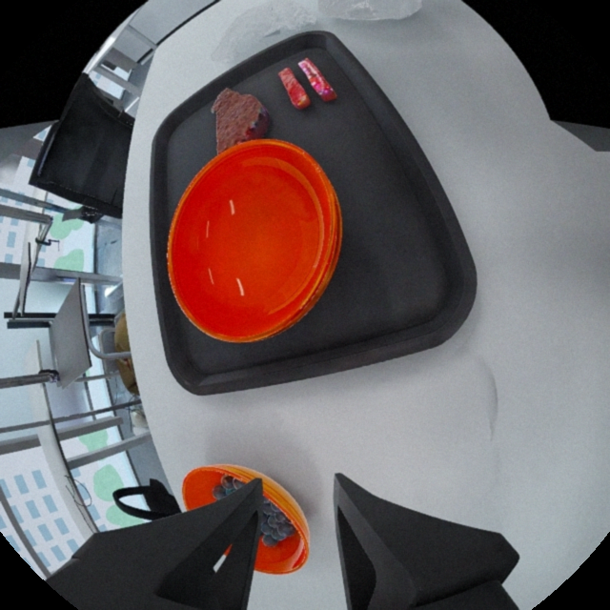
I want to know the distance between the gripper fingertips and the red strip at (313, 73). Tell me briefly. Around 35.7 cm, I'd say.
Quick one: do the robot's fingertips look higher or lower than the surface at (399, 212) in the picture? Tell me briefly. In the picture, the robot's fingertips appear lower than the surface at (399, 212).
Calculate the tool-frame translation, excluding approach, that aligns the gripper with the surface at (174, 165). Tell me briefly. Go 18.6 cm to the left and 28.3 cm up.
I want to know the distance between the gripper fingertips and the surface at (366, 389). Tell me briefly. Around 13.1 cm, I'd say.
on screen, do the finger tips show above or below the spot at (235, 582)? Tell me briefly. In the image, the finger tips are above the spot at (235, 582).
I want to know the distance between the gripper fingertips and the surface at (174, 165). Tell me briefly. Around 40.0 cm, I'd say.
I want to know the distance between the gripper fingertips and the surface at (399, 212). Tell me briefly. Around 20.4 cm, I'd say.
